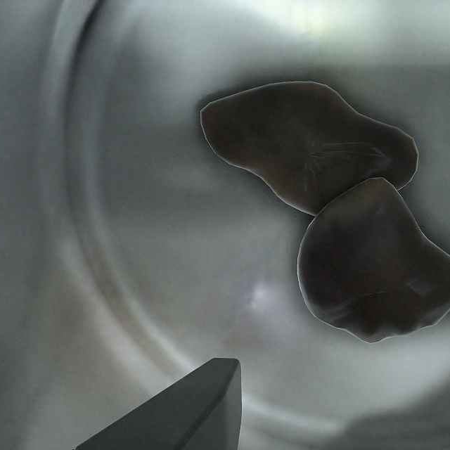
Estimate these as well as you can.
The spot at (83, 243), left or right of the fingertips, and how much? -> It's 6.7 cm left.
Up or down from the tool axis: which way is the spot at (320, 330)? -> The gripper should go down.
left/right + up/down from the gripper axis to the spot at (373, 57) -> Move the gripper 0.2 cm left and 4.4 cm up.
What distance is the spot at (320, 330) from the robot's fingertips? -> 6.8 cm.
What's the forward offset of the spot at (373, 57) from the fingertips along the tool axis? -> Approx. 6.4 cm.
